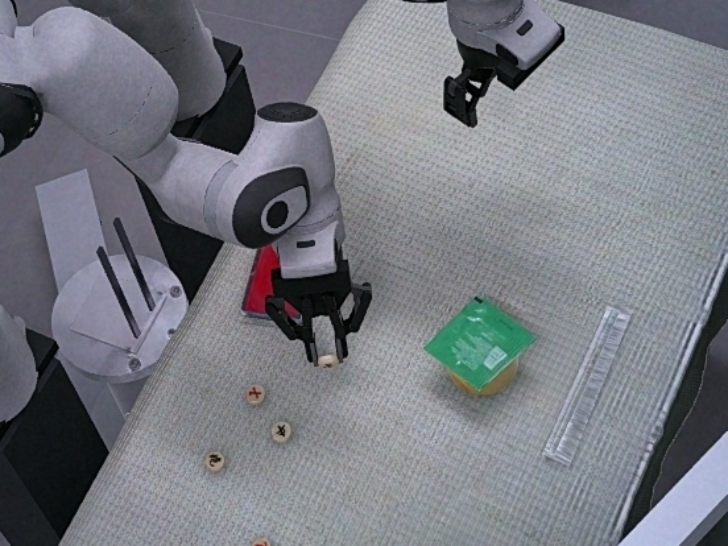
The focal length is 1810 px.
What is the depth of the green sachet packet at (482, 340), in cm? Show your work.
Real size ≈ 10.0 cm
Edge pixels: (452, 371), (508, 315)
Apparent size = √((508 − 452)² + (371 − 315)²) = 79 px
Distance from the camera = focal length × real size ÷ apparent size = 1810 × 10.0 ÷ 79 = 229.1 cm
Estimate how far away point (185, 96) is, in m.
2.434
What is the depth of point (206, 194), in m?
2.006
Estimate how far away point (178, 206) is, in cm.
203.9
